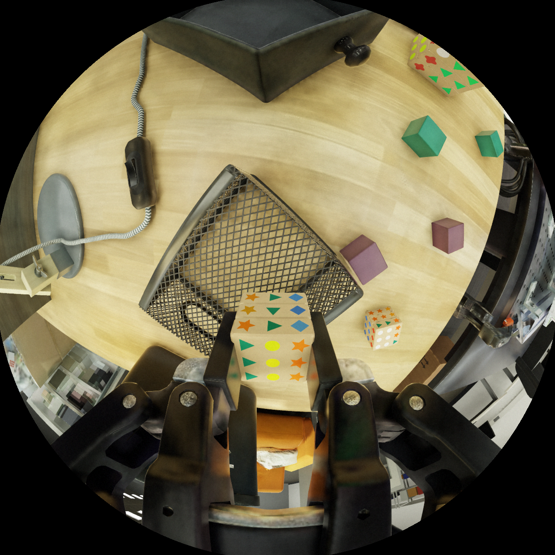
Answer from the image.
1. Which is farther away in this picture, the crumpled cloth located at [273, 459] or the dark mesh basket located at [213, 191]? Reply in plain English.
It's the crumpled cloth.
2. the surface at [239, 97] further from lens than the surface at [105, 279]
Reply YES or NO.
NO
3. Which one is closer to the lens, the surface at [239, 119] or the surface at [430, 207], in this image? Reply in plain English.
I'd say the surface at [239, 119].
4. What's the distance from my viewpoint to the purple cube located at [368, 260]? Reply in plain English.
I'd say 13.3 centimetres.
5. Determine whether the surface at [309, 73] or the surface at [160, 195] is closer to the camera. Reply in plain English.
The surface at [309, 73] is closest.
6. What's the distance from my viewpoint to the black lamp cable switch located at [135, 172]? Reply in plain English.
Its depth is about 10.8 centimetres.
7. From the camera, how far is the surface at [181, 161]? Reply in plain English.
The depth is 12.3 centimetres.
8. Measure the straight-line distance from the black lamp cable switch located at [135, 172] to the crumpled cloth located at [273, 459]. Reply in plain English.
197.8 centimetres or so.
